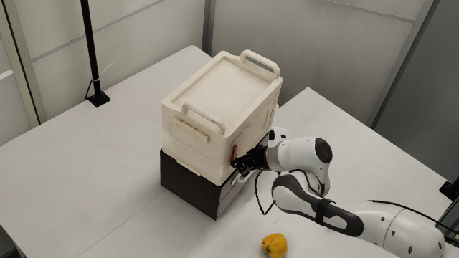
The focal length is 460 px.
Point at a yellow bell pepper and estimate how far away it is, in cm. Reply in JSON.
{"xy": [275, 248], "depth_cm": 153.5}
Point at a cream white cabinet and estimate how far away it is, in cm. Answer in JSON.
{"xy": [215, 135], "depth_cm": 133.9}
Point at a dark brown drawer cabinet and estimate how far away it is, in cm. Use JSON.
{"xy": [177, 174], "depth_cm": 160.8}
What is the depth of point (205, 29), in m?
2.41
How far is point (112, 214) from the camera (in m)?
1.63
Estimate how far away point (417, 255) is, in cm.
101.9
